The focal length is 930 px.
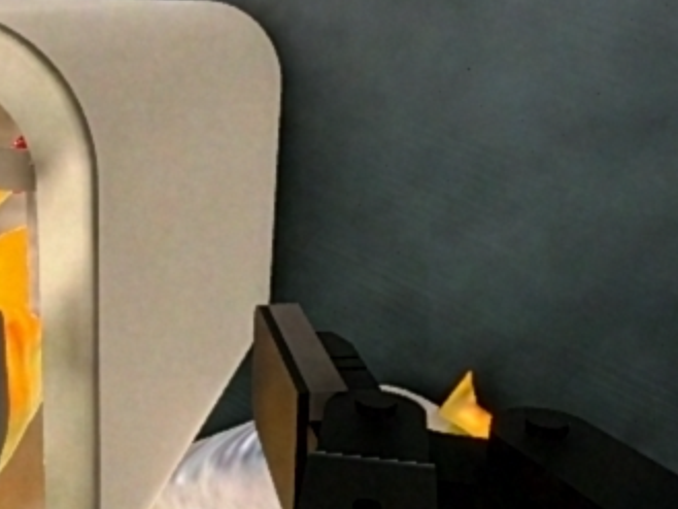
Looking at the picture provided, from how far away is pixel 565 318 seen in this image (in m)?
0.32

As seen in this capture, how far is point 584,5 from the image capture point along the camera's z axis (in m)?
0.29

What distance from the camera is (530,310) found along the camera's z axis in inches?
12.49

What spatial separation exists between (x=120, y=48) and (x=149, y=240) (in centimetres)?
4.0

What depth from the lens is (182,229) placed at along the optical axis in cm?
21.5

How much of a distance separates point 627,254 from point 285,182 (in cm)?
10.9

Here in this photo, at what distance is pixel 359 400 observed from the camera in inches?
4.41

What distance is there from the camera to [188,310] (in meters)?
0.23

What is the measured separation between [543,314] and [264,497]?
11.0 cm

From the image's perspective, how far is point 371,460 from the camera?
9.1 cm

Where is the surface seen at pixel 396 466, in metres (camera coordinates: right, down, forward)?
(0.005, 0.020, 0.090)

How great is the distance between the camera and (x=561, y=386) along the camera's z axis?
323 mm

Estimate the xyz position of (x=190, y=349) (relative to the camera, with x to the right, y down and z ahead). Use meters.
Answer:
(-0.038, 0.024, 0.234)

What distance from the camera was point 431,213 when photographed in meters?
0.31

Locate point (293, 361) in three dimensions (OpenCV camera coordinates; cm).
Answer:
(-0.7, 1.5, 12.8)
